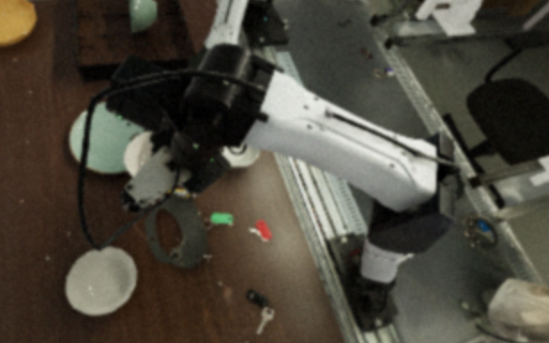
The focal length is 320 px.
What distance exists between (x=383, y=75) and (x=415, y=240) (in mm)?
812

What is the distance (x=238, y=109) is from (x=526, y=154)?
1.63 meters

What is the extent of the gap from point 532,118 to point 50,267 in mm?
1949

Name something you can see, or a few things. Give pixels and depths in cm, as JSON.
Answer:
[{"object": "grey key holder plate", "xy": [194, 234], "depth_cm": 67.4}, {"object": "green bowl", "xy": [140, 13], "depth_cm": 81.0}, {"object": "yellow dotted plate", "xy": [0, 29], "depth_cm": 76.6}, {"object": "beige bag", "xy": [548, 315], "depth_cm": 63.8}]

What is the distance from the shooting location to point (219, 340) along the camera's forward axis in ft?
2.00

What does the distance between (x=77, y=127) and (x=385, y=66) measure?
925mm

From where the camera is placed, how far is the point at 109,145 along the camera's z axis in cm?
71.1

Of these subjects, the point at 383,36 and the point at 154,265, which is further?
the point at 383,36

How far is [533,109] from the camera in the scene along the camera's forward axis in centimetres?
160.5

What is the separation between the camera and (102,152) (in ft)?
2.30

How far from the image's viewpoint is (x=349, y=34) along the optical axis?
109.8cm

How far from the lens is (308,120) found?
11.10 inches

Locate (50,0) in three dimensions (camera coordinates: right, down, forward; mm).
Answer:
(-639, -485, 857)

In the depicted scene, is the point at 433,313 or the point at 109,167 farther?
the point at 433,313

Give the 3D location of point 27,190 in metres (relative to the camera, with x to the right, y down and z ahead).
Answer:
(-0.520, 0.039, 0.633)

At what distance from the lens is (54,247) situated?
60.2 centimetres

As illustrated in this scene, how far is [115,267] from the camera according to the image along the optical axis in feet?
1.98

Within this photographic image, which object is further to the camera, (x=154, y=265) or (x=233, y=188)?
(x=233, y=188)
